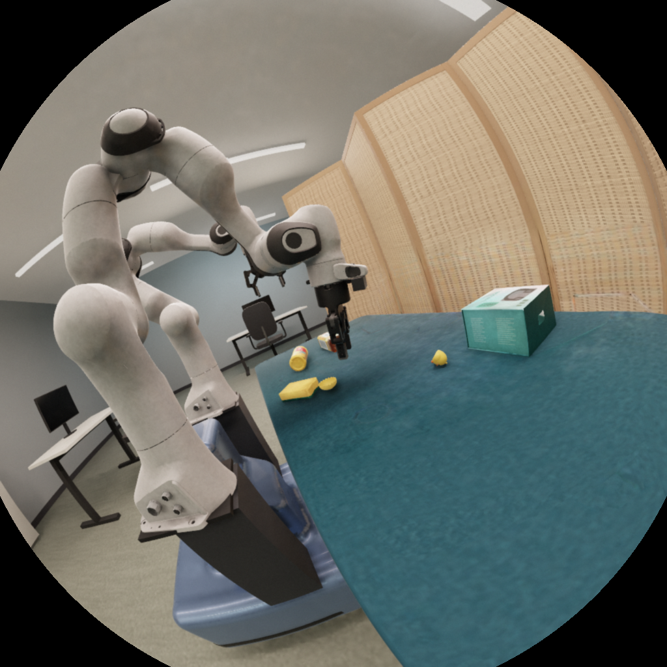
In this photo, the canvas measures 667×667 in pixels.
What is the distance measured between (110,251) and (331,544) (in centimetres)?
49.6

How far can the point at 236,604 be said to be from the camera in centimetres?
34.7

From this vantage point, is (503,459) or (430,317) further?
(430,317)

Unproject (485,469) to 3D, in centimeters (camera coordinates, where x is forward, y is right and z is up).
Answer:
(23.0, 17.6, -15.7)

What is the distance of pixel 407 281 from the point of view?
1241mm

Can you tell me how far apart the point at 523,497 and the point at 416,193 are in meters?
1.024

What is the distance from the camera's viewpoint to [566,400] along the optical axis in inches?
9.66

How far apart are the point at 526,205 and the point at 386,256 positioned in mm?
845

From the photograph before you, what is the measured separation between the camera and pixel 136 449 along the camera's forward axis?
282mm

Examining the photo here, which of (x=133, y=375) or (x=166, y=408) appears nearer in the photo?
(x=133, y=375)

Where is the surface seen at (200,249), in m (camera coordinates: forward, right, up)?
(0.842, -0.504, 0.319)

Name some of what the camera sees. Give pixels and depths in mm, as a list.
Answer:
- yellow sponge (310, 387): 642 mm

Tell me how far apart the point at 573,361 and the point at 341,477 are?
1.414ft

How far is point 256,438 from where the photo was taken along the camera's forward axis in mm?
808

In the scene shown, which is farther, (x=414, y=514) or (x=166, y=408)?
(x=166, y=408)

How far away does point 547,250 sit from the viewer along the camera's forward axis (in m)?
0.641

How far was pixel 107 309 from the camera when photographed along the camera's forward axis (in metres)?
0.217

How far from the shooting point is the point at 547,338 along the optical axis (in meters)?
0.409
